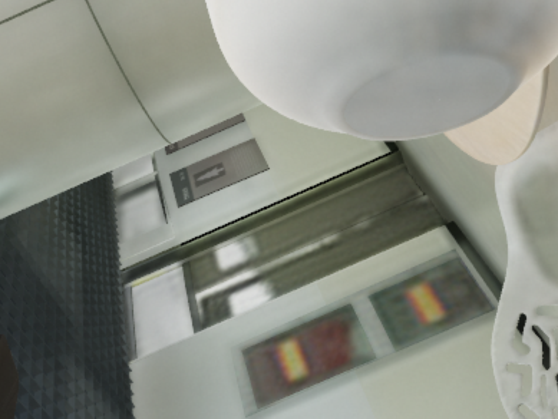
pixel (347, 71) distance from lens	134 mm
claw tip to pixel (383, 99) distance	51 mm
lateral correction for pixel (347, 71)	Right
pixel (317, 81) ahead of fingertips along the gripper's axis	36 mm
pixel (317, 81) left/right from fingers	Right: 6 mm
